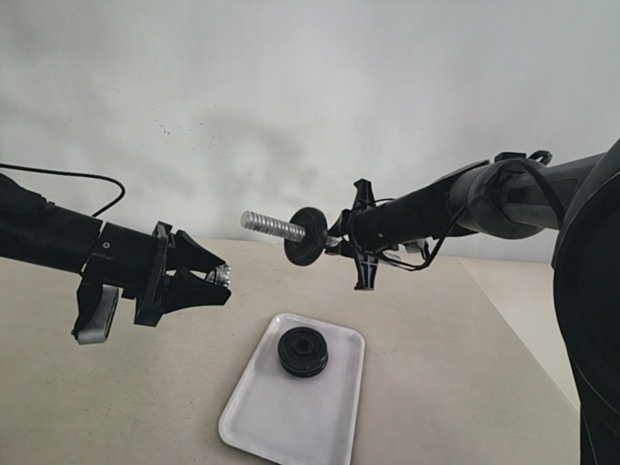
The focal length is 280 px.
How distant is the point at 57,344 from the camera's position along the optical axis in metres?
0.53

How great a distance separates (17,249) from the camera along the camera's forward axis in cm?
23.7

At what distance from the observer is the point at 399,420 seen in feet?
1.49

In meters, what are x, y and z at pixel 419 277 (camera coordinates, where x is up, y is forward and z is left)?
(-0.127, 0.796, -0.314)

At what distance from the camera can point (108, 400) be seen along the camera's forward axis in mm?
447

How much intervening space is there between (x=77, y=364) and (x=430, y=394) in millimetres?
631

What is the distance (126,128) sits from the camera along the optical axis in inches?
29.26

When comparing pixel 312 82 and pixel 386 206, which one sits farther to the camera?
pixel 312 82

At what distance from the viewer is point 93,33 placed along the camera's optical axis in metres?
0.64

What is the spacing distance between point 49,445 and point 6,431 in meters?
0.07

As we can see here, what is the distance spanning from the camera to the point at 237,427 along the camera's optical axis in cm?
42.2

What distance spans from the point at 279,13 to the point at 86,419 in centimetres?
83.7

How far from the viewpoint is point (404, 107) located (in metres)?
0.70

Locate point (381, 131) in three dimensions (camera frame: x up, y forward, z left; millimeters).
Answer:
(264, 729, -188)

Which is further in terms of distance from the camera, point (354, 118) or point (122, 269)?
point (354, 118)

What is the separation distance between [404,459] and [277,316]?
32.7cm
